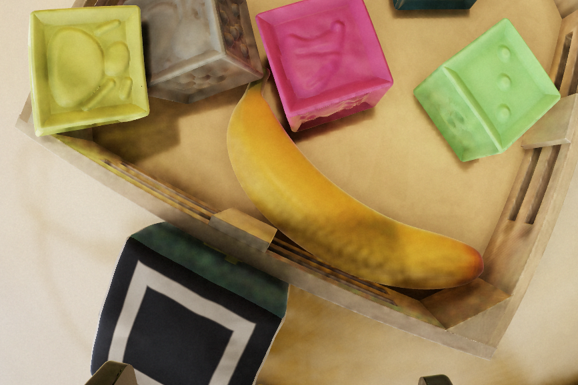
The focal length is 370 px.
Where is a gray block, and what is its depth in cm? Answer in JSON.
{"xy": [183, 12], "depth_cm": 16.5}
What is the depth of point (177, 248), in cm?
15.4
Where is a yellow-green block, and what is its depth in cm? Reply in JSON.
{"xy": [81, 83], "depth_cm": 13.8}
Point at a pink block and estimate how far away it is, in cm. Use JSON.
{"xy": [325, 66], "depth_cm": 16.9}
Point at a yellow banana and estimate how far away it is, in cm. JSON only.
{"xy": [253, 143], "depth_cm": 18.6}
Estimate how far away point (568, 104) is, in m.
0.179
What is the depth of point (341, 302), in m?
0.168
